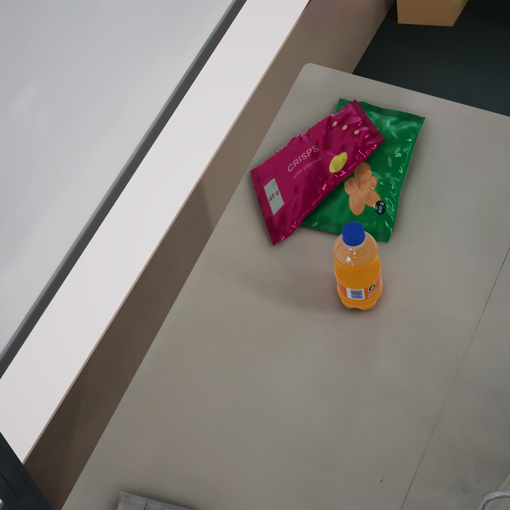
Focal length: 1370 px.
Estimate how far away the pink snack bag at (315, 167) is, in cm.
191.4
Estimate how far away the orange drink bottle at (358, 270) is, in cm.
174.9
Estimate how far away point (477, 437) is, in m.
1.698
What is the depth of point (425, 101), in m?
1.977
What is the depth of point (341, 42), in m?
2.870
